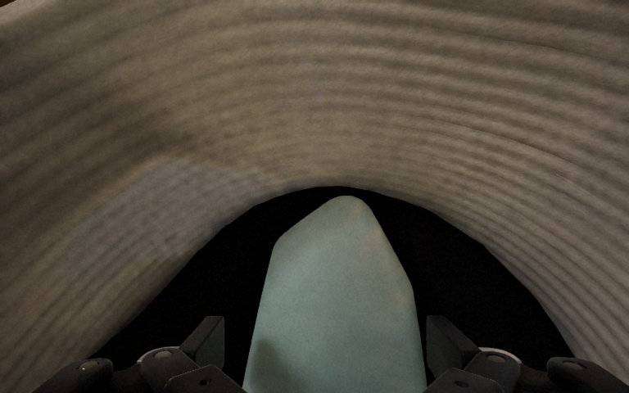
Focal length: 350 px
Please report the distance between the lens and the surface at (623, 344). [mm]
176 millimetres
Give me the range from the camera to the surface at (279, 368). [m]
0.16 metres
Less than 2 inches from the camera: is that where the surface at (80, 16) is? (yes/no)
no
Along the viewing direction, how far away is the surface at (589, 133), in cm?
13 centimetres
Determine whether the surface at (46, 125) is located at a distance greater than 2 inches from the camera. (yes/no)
yes
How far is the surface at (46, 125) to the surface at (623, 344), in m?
0.27 metres
